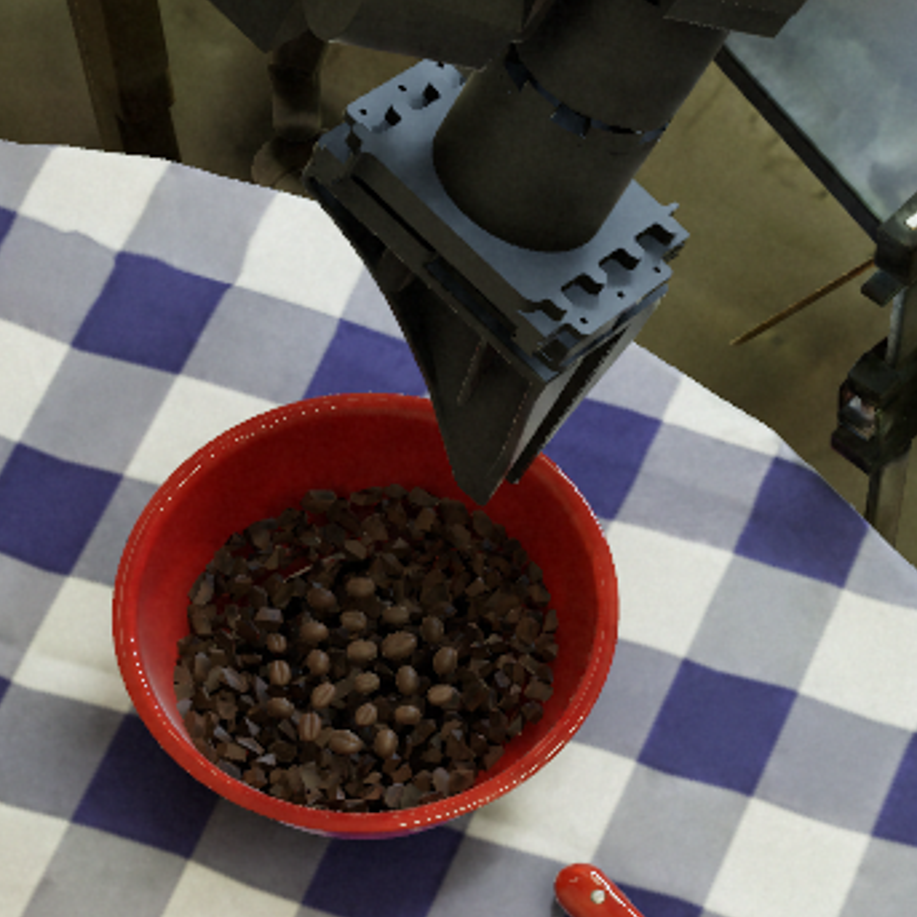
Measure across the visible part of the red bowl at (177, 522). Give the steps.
True size: about 16.3 cm
Edge pixels: (142, 510), (584, 721)
Size in the image = sqrt((584 - 142)^2 + (721 - 510)^2) = 490 px
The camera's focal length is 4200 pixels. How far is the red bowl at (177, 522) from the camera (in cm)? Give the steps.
Depth = focal length * true size / size in the image = 4200 * 16.3 / 490 = 139.7 cm
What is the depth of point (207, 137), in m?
2.43
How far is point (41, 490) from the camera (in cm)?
143.7
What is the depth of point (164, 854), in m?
1.37
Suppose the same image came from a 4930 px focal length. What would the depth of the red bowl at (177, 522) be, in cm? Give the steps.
Depth = focal length * true size / size in the image = 4930 * 16.3 / 490 = 164.0 cm
